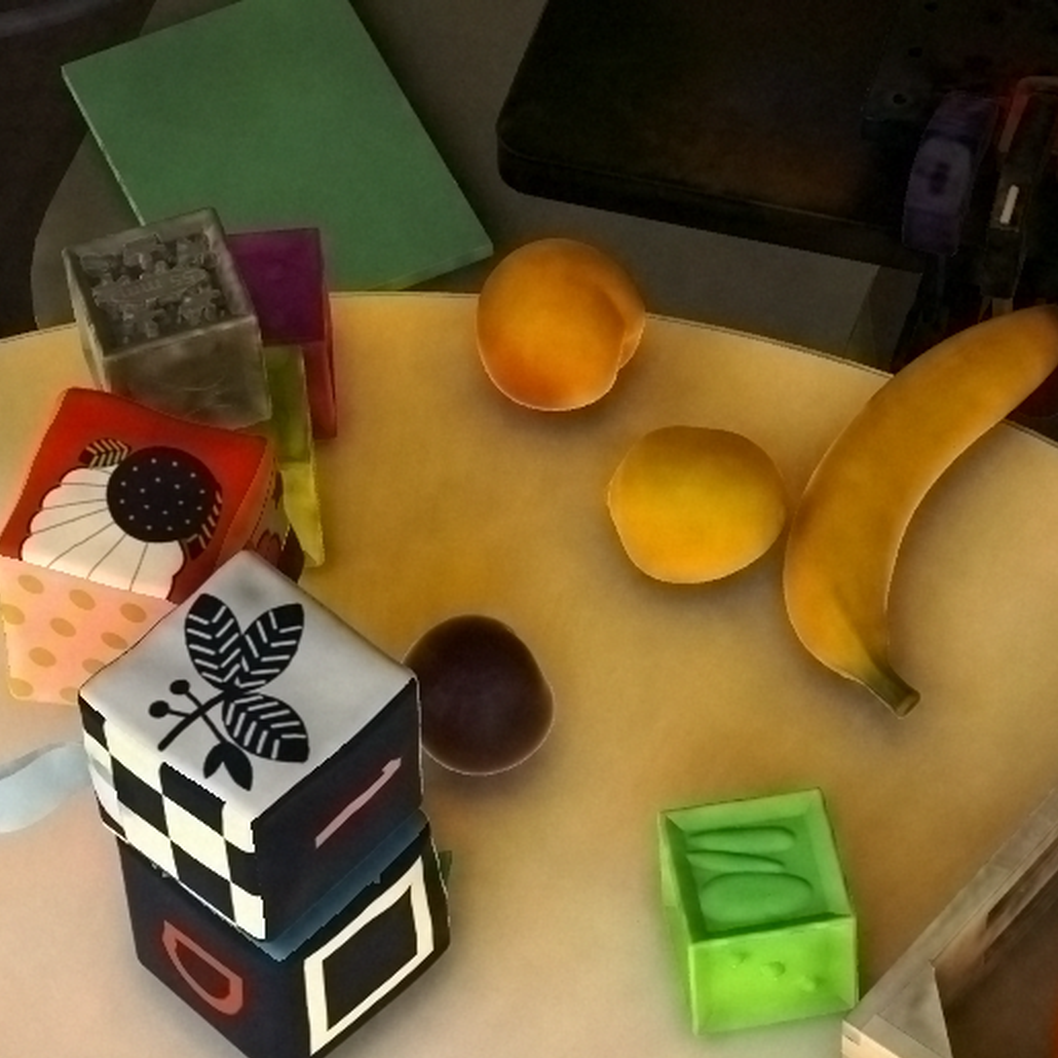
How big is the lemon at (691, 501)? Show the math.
True size ≈ 5.9 cm
Endpoints: (620, 537), (774, 460)
Apparent size = sqrt((774 - 620)^2 + (537 - 460)^2) = 172 px
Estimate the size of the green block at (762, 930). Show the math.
True size ≈ 7.5 cm
Endpoints: (740, 799), (778, 1020)
Apparent size = sqrt((778 - 740)^2 + (1020 - 799)^2) = 224 px
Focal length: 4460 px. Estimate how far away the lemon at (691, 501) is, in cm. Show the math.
Distance = focal length * true size / apparent size = 4460 * 5.9 / 172 = 153.0 cm
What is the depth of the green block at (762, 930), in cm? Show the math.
Distance = focal length * true size / apparent size = 4460 * 7.5 / 224 = 149.3 cm
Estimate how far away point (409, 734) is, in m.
1.383
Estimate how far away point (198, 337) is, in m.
1.524
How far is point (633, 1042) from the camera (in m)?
1.470
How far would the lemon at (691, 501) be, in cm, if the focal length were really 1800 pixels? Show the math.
Distance = focal length * true size / apparent size = 1800 * 5.9 / 172 = 61.7 cm
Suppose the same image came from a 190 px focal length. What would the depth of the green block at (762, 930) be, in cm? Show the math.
Distance = focal length * true size / apparent size = 190 * 7.5 / 224 = 6.4 cm
